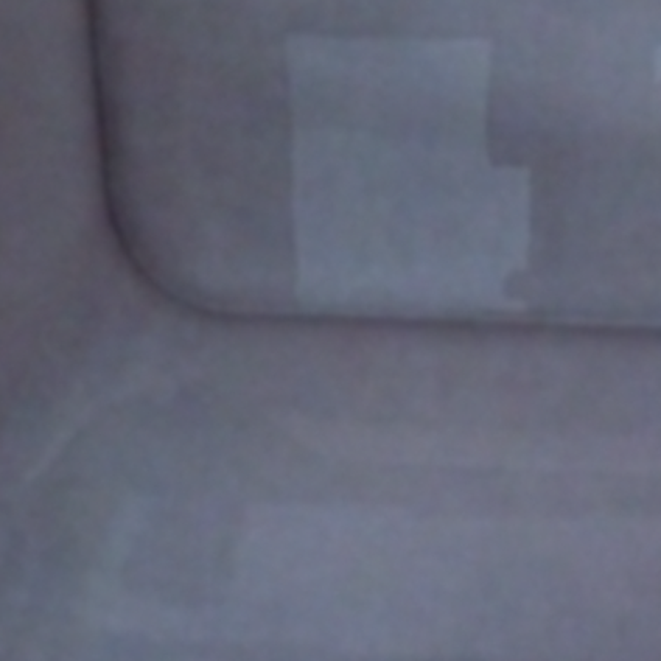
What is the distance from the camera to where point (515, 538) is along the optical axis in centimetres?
10.6

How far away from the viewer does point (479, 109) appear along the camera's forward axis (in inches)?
5.07

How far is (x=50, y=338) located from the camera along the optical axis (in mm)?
127

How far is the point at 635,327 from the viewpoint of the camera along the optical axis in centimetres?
12.9

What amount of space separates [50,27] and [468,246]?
5.4 cm

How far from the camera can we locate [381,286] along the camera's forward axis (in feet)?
0.446

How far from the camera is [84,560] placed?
0.112 metres

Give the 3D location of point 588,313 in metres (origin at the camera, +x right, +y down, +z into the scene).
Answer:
(0.034, -0.002, 0.130)

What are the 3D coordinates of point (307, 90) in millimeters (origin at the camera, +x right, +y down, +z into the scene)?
(-2, -29, 133)

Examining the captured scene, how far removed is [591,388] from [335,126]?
0.152 feet

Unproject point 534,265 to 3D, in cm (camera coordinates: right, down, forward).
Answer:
(2.7, -0.8, 13.1)

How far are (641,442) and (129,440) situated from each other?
0.200ft

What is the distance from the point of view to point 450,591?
0.336 feet

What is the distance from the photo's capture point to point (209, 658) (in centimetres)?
10.1

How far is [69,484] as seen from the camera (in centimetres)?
11.9
